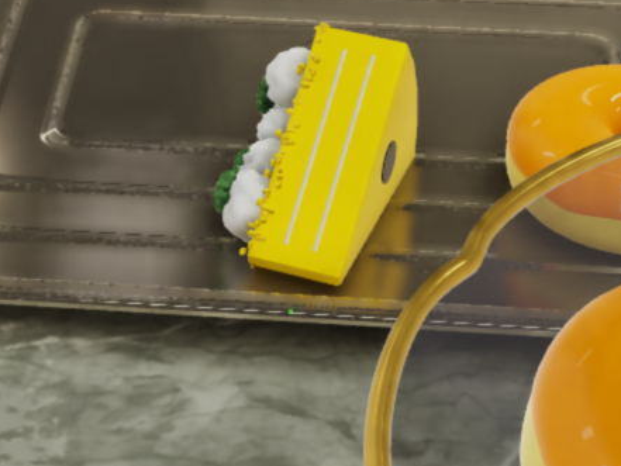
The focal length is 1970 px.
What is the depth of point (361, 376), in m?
0.485
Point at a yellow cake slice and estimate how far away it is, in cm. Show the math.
Location: (309, 107)
Endpoints: (272, 270), (373, 36)
Apparent span = sqrt((373 - 272)**2 + (270 - 36)**2) = 255 px
True span ~ 6.9 cm
Distance from the camera = focal length * true span / apparent span = 1970 * 6.9 / 255 = 53.3 cm
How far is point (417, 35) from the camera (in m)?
0.622
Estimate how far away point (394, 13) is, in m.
0.635
